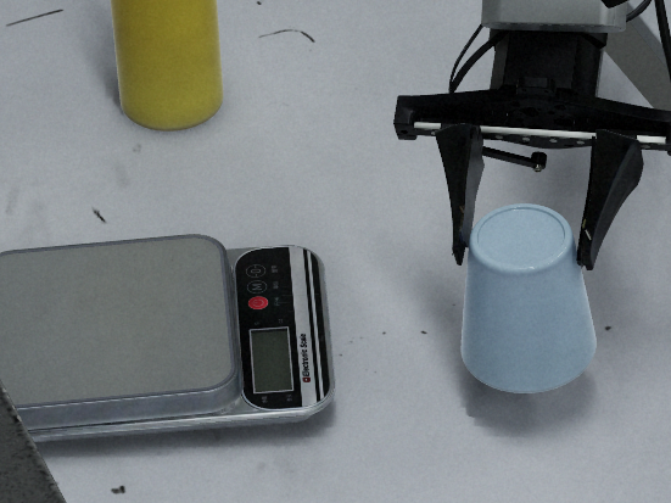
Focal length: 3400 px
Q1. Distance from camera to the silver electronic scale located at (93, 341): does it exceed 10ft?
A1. no

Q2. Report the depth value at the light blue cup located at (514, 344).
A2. 6.0ft

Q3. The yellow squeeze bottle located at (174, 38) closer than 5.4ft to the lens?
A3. no

